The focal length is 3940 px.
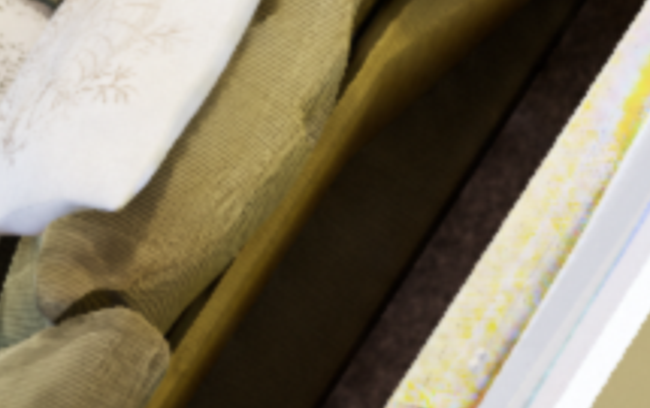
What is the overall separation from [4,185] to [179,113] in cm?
24.8

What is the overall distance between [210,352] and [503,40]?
649 mm

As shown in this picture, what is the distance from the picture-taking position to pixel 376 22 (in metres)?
4.706

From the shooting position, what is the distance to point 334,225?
4.729 metres

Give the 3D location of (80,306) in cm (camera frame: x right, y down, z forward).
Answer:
(-25.8, 10.8, 414.7)

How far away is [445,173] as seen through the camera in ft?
15.609

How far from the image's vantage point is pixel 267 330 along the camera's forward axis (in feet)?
15.385

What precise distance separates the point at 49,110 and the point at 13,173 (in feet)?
0.266

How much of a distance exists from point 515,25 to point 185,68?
2.479ft

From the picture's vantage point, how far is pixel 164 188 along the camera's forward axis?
13.627ft

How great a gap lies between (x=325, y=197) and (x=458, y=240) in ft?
1.102

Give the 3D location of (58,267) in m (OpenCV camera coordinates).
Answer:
(-0.280, 0.067, 4.141)

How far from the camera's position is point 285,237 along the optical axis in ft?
14.574

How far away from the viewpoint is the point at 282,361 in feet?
15.360

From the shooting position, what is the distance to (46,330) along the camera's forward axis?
4.209 metres

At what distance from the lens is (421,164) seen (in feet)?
15.607

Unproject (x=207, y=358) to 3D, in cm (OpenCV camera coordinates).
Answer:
(-13.2, 17.3, 441.2)
